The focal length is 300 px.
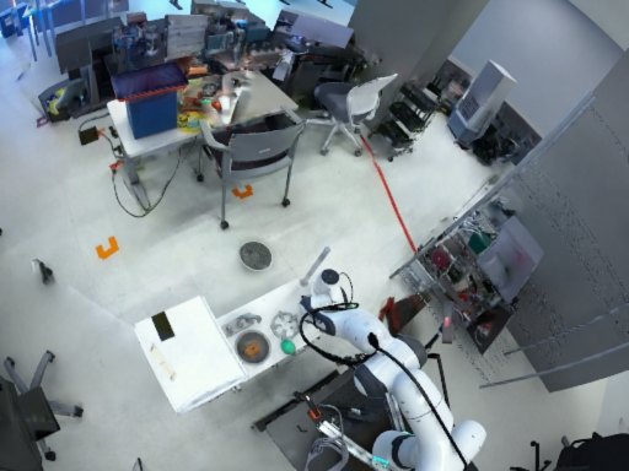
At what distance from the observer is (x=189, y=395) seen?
73.3 cm

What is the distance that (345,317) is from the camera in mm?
869

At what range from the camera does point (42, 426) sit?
666 millimetres

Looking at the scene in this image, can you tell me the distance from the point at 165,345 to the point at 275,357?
56.9cm

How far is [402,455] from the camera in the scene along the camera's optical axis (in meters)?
0.71

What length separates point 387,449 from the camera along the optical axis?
2.594 ft

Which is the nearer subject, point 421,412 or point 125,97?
point 421,412

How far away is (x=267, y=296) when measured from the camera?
4.498 feet

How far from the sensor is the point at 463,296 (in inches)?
74.11

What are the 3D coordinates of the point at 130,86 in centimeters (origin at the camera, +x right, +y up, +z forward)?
(-99.7, 81.1, 125.9)

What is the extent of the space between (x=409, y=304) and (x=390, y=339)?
1.39 meters

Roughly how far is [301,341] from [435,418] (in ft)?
2.64

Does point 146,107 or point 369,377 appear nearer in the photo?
point 369,377

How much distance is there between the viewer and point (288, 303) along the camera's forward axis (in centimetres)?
138.4

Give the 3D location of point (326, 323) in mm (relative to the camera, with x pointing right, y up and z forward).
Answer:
(36, -274, 900)

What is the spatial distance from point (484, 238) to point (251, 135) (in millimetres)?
1427

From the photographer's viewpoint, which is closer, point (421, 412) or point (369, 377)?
point (421, 412)
